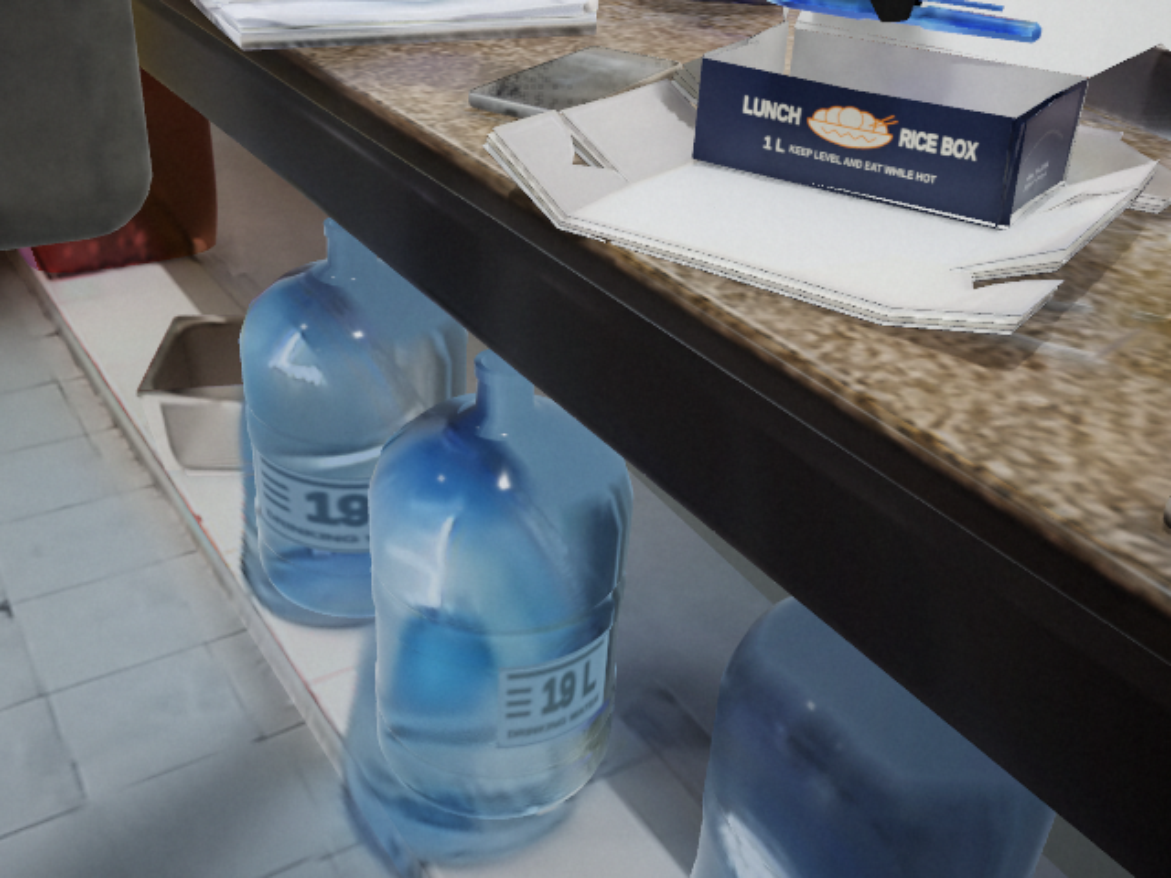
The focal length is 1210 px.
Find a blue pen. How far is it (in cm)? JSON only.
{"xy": [928, 15], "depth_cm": 60.6}
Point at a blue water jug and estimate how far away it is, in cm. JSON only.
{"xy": [518, 719], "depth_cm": 120.3}
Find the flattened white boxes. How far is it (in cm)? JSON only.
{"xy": [815, 235], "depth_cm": 58.9}
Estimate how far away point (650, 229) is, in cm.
58.9
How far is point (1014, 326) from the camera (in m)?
0.49
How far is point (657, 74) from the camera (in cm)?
83.1
